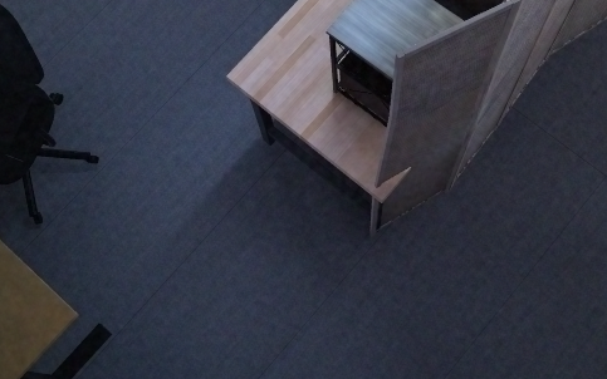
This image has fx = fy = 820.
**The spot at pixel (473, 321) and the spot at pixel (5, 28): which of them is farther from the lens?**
spot at pixel (473, 321)

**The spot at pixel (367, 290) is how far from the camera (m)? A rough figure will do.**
3.6

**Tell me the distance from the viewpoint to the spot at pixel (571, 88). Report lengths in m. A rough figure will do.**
3.8

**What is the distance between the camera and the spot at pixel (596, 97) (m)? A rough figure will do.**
3.8

